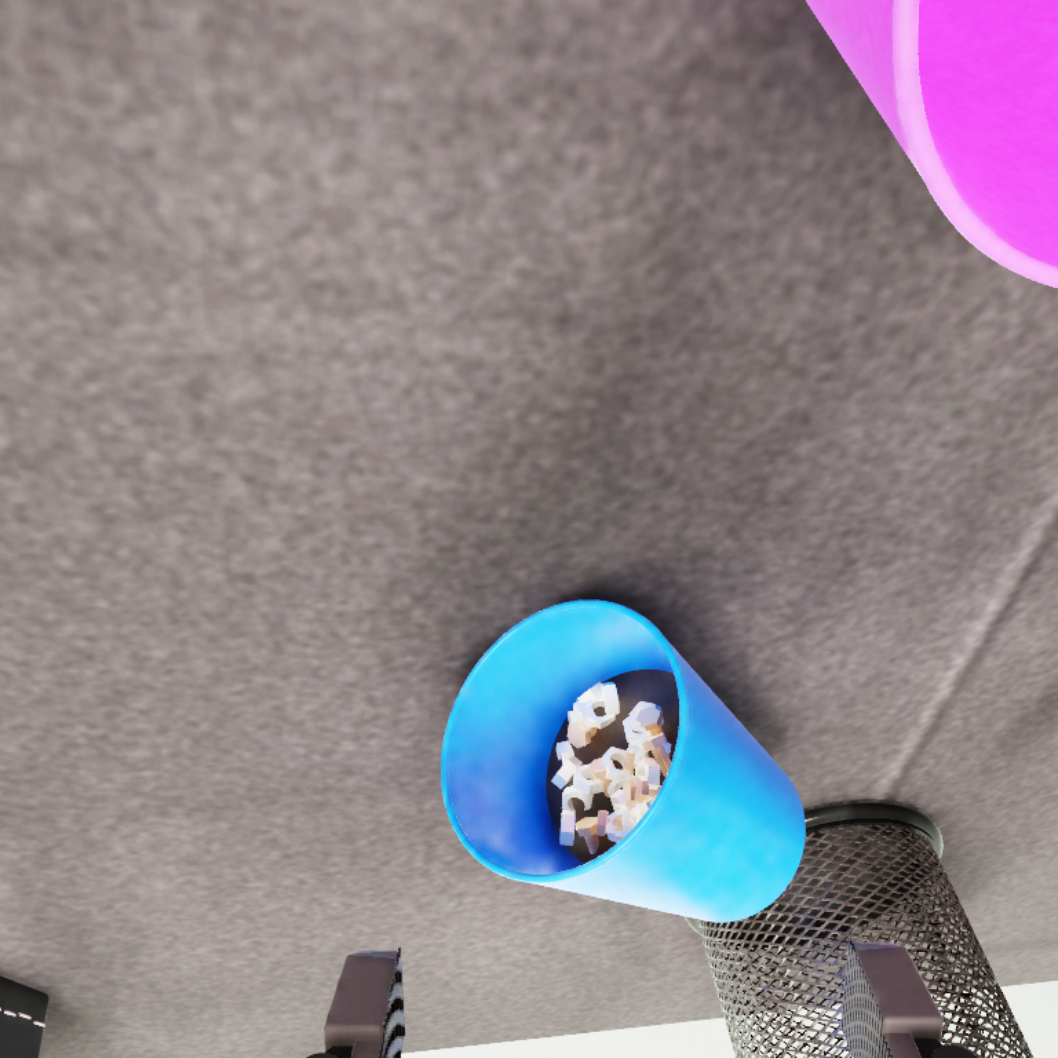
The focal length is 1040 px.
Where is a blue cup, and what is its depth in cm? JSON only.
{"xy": [745, 850], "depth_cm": 23.0}
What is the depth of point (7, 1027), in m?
0.30
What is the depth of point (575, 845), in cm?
23.7
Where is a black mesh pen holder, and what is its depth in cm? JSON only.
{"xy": [908, 818], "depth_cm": 32.3}
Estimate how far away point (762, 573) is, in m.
0.24
